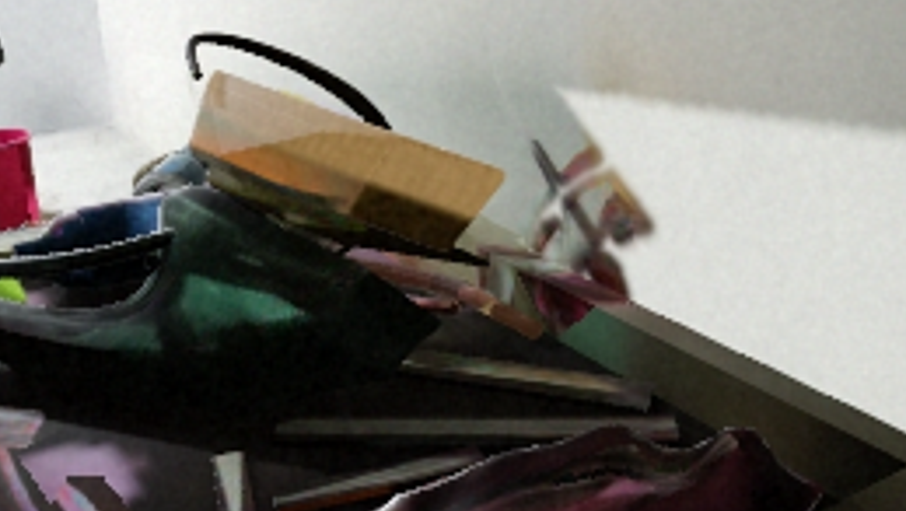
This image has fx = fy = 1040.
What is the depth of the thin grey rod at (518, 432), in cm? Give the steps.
True size ≈ 21.2 cm
Endpoints: (272, 432), (677, 432)
Size in the image = 677 - 272 = 405 px
Distance = focal length · true size / size in the image = 1040 · 21.2 / 405 = 54.4 cm
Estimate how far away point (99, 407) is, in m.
0.59
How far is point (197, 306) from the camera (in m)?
0.57
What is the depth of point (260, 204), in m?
0.59
